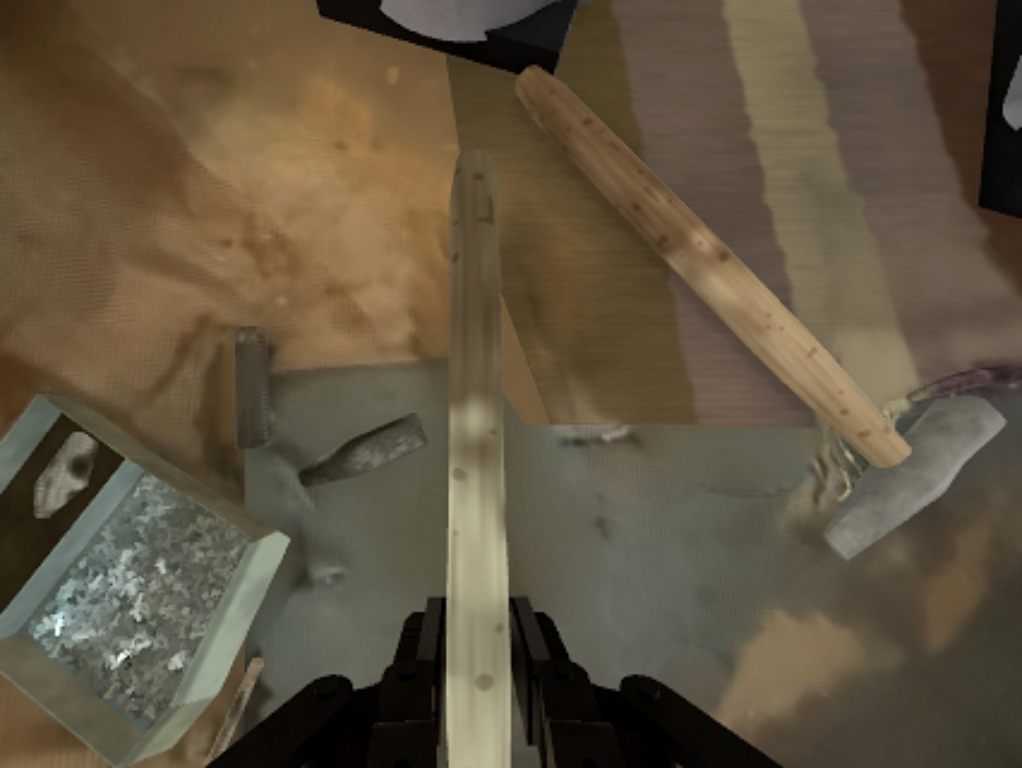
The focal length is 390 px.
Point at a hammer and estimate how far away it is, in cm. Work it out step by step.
Position in the image: (612, 166)
Edge pixels: (516, 80), (934, 498)
Apparent size = √((934 − 516)² + (498 − 80)²) = 591 px
Physical size ≈ 33.0 cm
Depth = focal length × physical size / apparent size = 390 × 33.0 / 591 = 21.8 cm
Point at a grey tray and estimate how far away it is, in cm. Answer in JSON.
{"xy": [25, 558], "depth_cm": 20.7}
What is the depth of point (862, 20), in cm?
28.4
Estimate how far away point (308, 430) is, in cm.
22.6
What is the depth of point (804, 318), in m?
0.241
